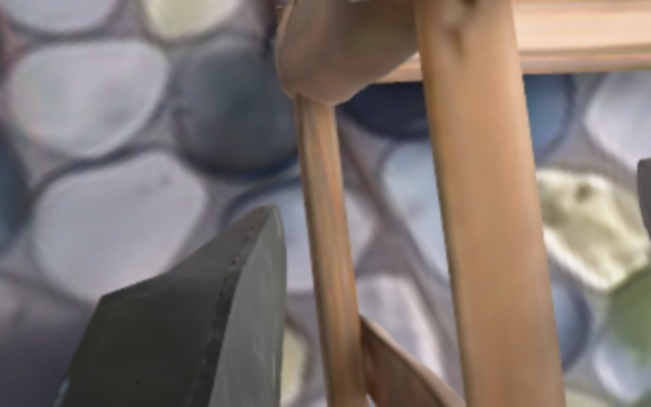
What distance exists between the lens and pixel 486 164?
0.369ft

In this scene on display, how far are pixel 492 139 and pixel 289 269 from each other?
0.232 m

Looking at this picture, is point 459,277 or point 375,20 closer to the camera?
point 459,277

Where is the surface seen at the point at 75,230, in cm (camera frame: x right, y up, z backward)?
(-7.1, -0.8, -32.9)

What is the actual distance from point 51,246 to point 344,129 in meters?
0.090

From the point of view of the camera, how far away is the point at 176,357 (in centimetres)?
9.2

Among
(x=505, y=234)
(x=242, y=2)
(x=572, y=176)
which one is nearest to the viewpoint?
(x=505, y=234)

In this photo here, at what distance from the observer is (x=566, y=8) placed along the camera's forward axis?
1.104 feet

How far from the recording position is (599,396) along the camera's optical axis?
365 mm

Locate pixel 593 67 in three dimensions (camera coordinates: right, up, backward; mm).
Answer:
(79, 40, -338)

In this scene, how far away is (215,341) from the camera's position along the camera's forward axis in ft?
0.304

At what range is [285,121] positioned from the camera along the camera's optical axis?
0.335 meters

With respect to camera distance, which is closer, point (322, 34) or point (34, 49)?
point (322, 34)

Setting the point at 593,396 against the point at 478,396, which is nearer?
the point at 478,396

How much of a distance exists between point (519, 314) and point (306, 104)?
19.5 centimetres

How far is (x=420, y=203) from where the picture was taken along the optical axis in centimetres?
34.6

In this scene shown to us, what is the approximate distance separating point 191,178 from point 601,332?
137 millimetres

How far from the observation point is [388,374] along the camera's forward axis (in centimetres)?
27.6

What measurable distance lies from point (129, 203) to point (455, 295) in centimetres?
22.7

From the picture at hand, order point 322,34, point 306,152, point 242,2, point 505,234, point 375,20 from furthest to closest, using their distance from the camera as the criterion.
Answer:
point 242,2, point 306,152, point 322,34, point 375,20, point 505,234

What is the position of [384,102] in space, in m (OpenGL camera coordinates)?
(0.017, 0.030, -0.339)

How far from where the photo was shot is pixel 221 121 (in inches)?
13.06

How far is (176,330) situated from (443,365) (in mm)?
266
